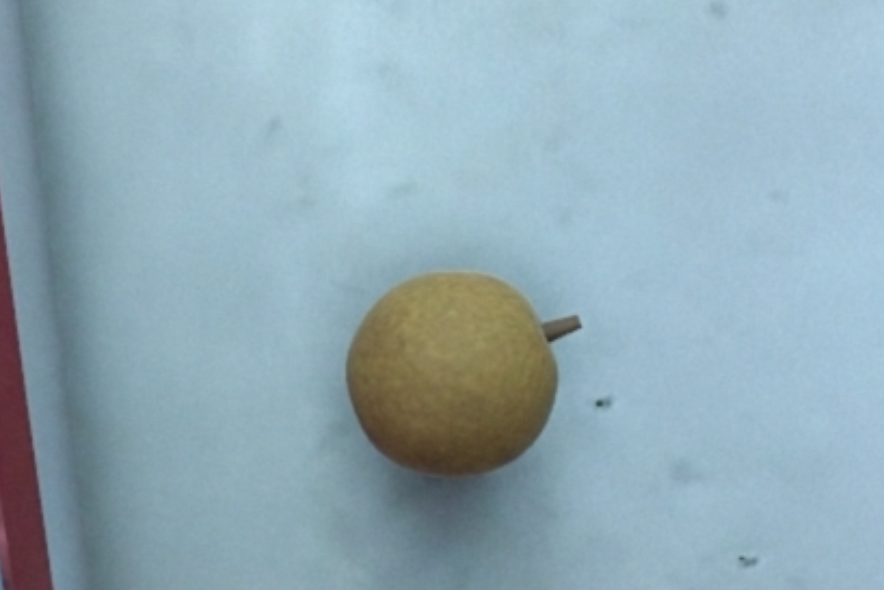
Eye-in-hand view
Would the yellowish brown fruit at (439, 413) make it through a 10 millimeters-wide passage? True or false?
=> false
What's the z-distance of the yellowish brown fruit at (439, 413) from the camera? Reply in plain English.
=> The yellowish brown fruit at (439, 413) lies at roughly 123 millimeters from the camera.
